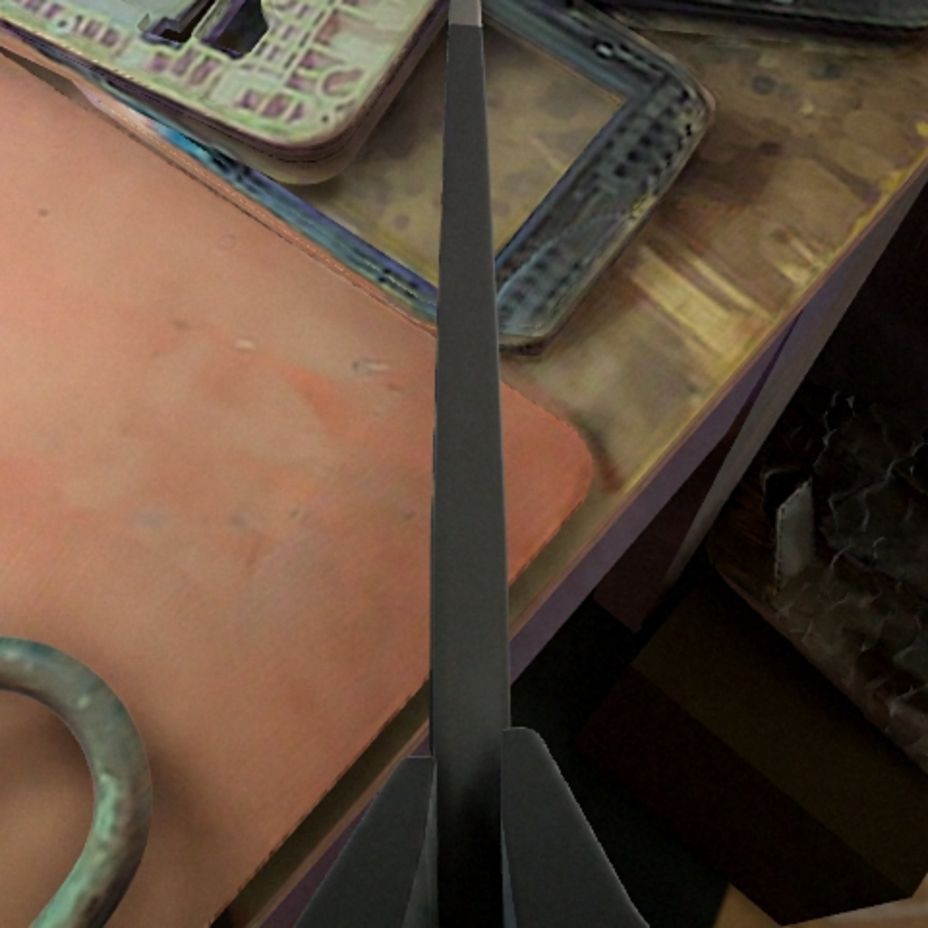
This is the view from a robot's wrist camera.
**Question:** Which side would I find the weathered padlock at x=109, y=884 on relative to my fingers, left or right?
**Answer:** Left.

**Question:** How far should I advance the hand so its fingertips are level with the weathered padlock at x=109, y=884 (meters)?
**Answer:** 0.015 m.

